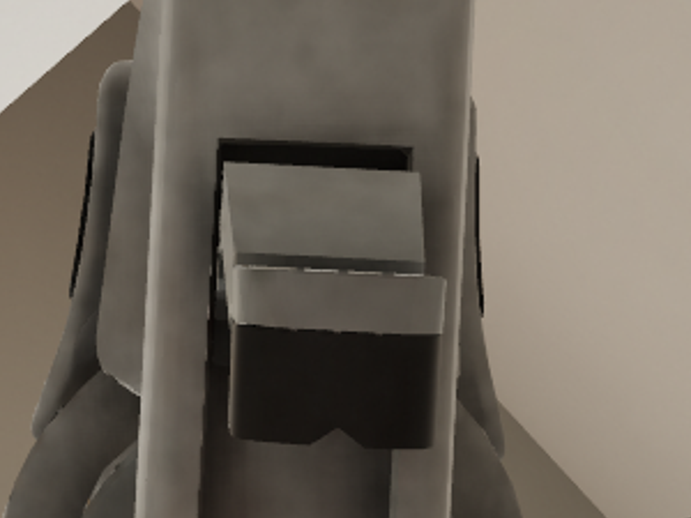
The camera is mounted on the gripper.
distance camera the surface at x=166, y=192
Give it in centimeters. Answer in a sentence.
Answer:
Judging by eye, the surface at x=166, y=192 is 17.1 centimeters from the camera.
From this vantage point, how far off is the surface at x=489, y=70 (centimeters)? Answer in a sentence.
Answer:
The surface at x=489, y=70 appears at a camera distance of 142.1 centimeters.
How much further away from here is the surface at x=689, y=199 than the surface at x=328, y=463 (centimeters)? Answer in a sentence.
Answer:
The distance from the camera to the surface at x=689, y=199 minus the distance to the surface at x=328, y=463 comes out to 109.6 centimeters.
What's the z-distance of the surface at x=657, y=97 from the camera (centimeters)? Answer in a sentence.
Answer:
The distance between the lens and the surface at x=657, y=97 is 117.1 centimeters.
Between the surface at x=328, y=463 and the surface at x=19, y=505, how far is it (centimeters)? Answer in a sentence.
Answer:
The vector from the surface at x=19, y=505 to the surface at x=328, y=463 has a length of 8.3 centimeters.
